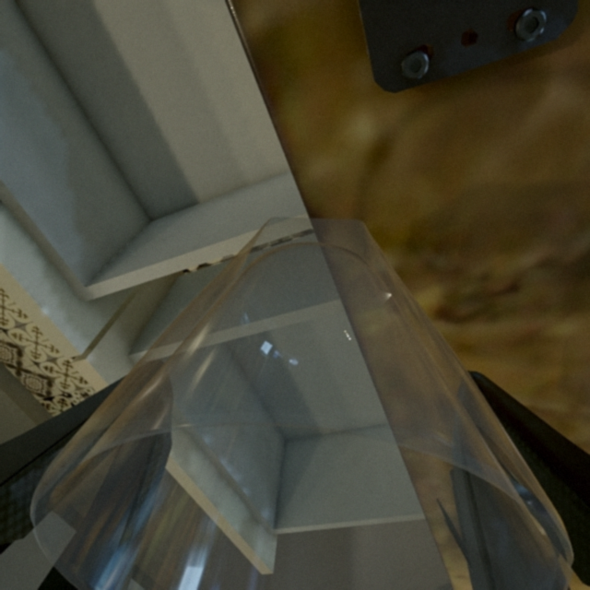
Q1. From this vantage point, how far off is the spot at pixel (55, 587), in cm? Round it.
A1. 7 centimeters or so.

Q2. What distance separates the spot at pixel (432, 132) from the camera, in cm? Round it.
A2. Its depth is about 18 centimeters.

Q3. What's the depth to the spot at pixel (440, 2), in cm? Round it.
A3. Close to 13 centimeters.

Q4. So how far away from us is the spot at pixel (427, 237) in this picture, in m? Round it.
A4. Depth: 0.21 meters.

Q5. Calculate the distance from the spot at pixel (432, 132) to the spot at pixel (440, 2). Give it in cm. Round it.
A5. Best guess: 6 centimeters.

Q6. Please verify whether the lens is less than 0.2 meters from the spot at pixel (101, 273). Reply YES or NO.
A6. NO

